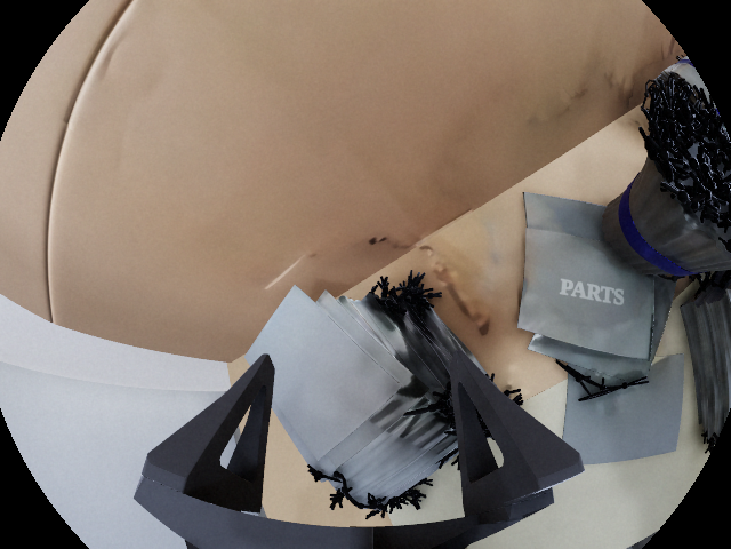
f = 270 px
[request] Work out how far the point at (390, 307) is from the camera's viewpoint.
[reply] around 293 millimetres
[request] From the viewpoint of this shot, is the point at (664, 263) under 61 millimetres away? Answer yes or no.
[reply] no
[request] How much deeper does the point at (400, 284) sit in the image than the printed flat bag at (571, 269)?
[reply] around 133 millimetres
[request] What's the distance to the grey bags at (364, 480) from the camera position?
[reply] around 243 millimetres
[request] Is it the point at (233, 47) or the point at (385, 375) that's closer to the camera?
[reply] the point at (233, 47)
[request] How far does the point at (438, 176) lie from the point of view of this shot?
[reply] around 299 millimetres
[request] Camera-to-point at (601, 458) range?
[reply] around 181 millimetres
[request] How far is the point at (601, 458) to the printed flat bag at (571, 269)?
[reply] around 249 millimetres
